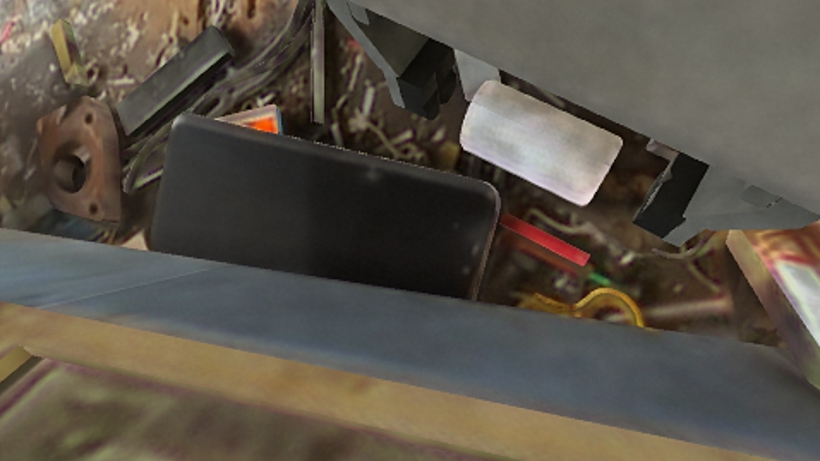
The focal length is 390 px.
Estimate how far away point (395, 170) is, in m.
0.168
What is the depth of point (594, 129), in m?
0.138
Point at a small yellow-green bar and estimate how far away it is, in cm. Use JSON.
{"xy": [66, 48], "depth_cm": 20.6}
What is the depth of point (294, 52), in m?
0.185
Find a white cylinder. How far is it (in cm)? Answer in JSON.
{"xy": [512, 127], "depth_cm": 14.0}
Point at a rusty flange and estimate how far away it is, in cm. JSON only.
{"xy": [55, 137], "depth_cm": 20.4}
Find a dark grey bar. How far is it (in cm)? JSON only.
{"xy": [156, 91], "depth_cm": 19.6}
